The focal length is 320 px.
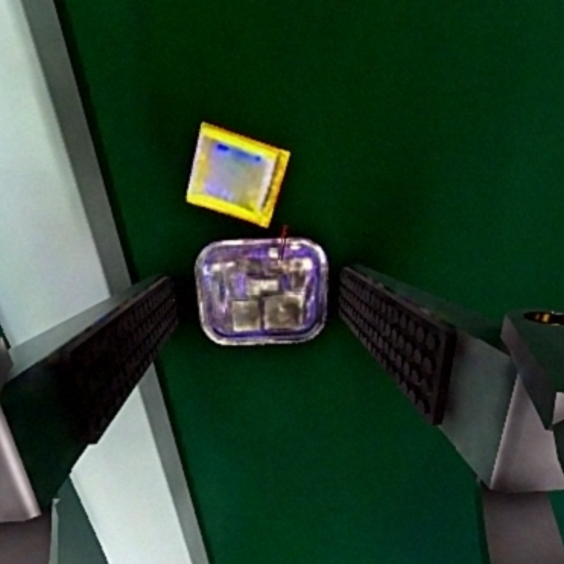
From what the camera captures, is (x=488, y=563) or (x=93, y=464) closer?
(x=488, y=563)

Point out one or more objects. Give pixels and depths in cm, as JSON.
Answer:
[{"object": "clear rounded rectangular module", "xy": [263, 277], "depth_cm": 12.6}]

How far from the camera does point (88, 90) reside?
0.382ft

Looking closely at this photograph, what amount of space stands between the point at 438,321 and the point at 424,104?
0.309ft

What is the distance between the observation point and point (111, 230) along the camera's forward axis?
0.122m

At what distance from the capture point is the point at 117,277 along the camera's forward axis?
0.119 metres

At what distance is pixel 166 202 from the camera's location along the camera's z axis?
0.125 m

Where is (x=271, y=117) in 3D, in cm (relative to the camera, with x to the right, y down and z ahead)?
(-0.5, -5.3, 12.4)

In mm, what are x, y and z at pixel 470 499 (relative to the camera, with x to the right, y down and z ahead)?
(102, 123, 167)

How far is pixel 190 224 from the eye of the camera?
0.418 feet

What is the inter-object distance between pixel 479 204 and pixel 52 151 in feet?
0.489

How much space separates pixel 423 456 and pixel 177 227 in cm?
16.2

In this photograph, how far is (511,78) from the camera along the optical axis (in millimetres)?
129

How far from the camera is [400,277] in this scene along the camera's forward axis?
0.456ft

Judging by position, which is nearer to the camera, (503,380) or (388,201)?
(503,380)

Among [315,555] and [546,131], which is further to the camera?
[315,555]

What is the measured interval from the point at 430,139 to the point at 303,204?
5.0 cm

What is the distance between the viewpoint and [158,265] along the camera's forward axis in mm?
129
